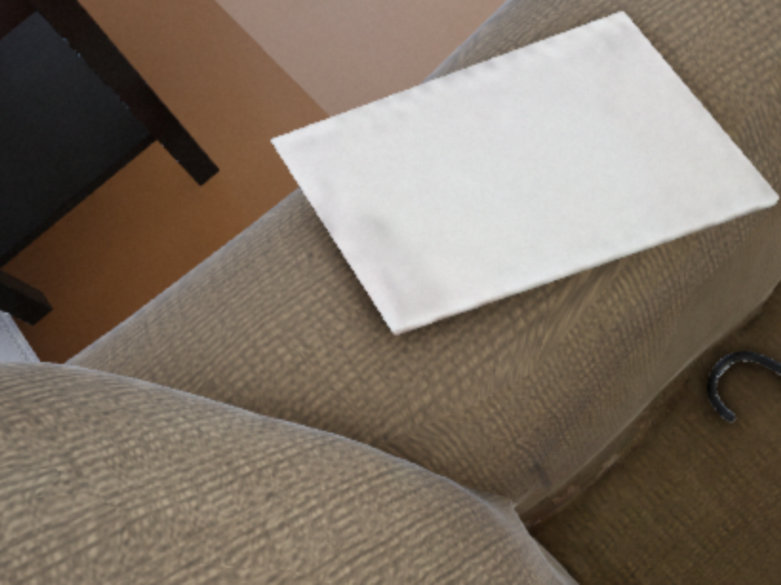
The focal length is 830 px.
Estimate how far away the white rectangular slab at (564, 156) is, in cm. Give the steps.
True size ~ 19.7 cm
Edges: (335, 240), (702, 106)
Apparent size = sqrt((702 - 335)**2 + (240 - 106)**2) = 391 px
Distance from the camera = focal length * true size / apparent size = 830 * 19.7 / 391 = 41.8 cm
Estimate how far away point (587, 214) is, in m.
0.409
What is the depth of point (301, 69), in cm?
139.0
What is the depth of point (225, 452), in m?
0.338
